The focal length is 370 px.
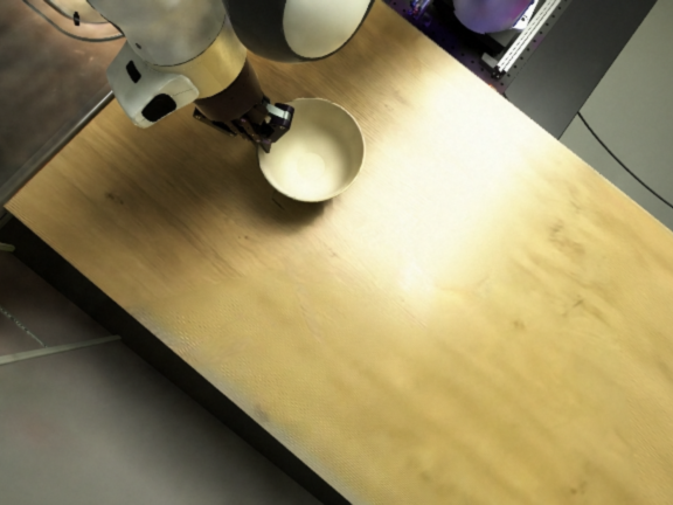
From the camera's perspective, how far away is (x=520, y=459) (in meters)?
0.554

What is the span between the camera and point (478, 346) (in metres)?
0.569

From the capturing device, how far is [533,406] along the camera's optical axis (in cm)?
56.6

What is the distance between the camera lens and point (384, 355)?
1.813 ft

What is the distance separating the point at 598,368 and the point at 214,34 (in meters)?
0.681

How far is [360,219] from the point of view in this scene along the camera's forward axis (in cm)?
57.6

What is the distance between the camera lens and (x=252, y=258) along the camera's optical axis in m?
0.551

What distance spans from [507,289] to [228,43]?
0.511m

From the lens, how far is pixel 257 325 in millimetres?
539

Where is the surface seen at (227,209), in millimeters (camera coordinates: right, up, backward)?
(-168, 65, -557)

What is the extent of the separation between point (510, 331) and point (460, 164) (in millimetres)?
274

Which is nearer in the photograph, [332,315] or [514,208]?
[332,315]

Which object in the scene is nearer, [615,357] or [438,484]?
[438,484]

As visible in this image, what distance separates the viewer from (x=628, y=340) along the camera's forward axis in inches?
23.43

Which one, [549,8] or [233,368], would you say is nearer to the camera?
[233,368]

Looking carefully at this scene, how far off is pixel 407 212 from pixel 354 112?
18.3 cm

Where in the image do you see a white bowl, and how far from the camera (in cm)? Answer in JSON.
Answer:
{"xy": [335, 147], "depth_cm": 56.4}

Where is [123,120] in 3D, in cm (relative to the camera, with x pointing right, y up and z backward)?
(-33.1, 20.3, -55.8)
